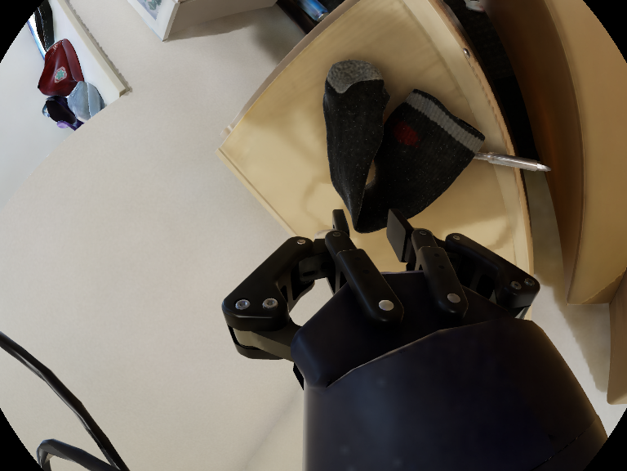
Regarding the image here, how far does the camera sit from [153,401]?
13.67 inches

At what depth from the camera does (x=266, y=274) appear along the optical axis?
96mm

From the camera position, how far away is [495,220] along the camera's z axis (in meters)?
0.219

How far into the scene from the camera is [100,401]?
272 mm

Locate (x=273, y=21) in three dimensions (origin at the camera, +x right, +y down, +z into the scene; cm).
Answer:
(-13.5, -72.6, 60.9)

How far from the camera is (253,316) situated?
2.99 inches

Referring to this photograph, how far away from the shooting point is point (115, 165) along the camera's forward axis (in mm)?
349

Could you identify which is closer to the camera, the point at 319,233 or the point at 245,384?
the point at 319,233

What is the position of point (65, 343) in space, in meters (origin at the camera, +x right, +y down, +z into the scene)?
(-0.453, 0.196, 0.254)

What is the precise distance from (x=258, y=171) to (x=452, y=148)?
0.301 m

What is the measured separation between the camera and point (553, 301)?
32.0 centimetres

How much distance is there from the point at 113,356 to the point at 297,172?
47.3cm

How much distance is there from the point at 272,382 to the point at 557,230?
81.6 centimetres

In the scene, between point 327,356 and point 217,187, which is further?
point 217,187

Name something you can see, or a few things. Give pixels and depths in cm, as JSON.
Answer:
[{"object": "dark red cap", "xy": [82, 78], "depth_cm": 35.1}, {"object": "orange handled screwdriver", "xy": [498, 159], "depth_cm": 15.8}, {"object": "black sock", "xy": [426, 168], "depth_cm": 18.4}]

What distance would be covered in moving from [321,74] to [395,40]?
83mm

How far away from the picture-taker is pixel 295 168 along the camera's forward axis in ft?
1.103

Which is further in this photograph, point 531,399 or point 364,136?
point 364,136
